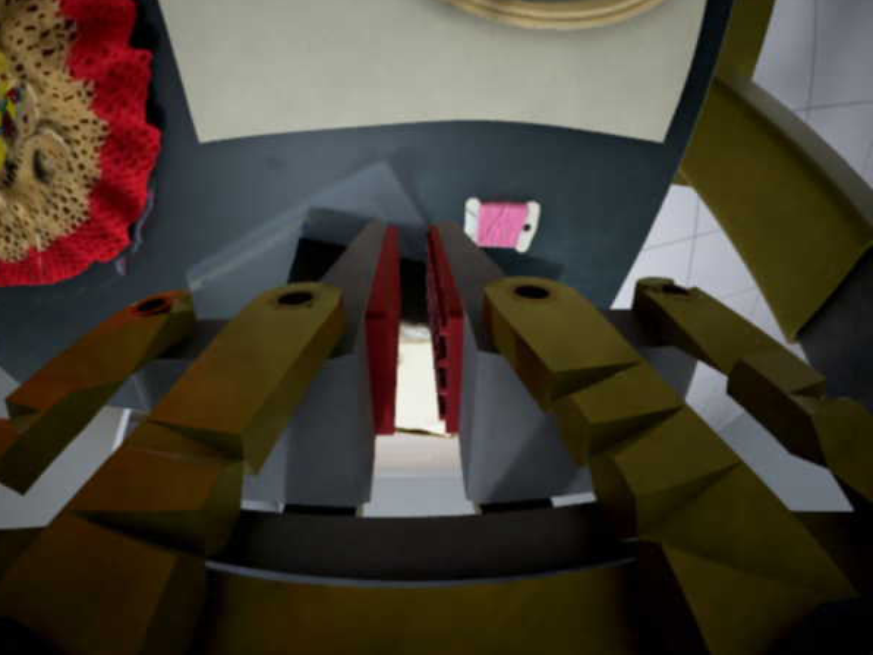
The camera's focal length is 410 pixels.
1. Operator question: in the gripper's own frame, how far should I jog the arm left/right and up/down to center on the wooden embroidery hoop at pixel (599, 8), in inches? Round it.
3 to the right / 4 up
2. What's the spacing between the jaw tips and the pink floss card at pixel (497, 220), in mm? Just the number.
128
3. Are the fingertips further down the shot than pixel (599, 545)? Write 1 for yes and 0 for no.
0
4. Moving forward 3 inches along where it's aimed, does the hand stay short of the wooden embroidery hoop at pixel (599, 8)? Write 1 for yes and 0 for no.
0
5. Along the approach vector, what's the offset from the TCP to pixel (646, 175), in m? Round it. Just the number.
0.11
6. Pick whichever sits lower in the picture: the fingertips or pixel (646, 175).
the fingertips
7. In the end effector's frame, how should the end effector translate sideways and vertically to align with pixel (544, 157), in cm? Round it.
7 to the right / 3 up
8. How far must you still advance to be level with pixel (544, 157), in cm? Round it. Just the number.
11
